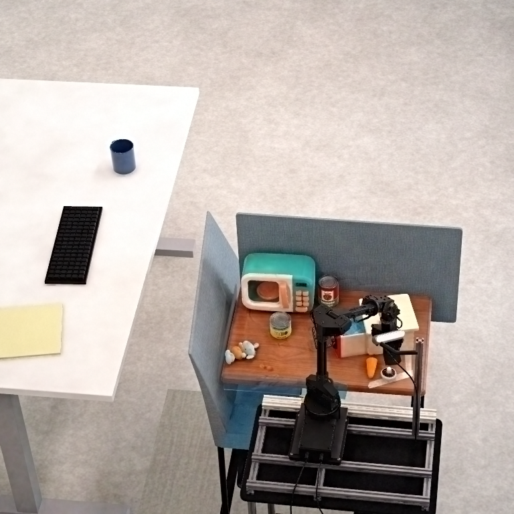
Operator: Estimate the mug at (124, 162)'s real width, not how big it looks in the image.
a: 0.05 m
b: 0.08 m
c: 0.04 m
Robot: b
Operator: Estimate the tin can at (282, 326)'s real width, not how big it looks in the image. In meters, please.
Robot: 0.06 m
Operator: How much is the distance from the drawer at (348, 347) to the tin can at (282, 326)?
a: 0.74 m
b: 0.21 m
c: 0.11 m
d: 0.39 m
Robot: b
